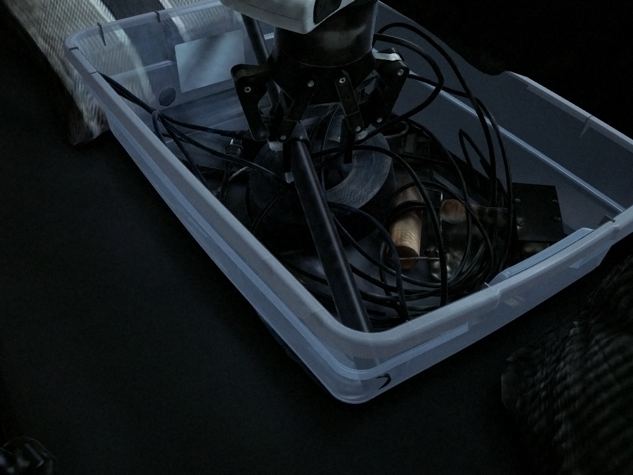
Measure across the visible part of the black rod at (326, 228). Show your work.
True span ≈ 2.4 cm
Edge pixels: (311, 234), (335, 226)
Span in the image = √((335 − 311)² + (234 − 226)²) = 25 px
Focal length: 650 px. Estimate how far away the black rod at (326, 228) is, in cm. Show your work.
Depth = focal length × true span / span in the image = 650 × 2.4 / 25 = 62.4 cm
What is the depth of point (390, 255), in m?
0.67
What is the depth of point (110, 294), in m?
0.64
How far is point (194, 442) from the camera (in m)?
0.53
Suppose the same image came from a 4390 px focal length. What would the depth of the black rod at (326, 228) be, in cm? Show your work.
Depth = focal length × true span / span in the image = 4390 × 2.4 / 25 = 421.4 cm
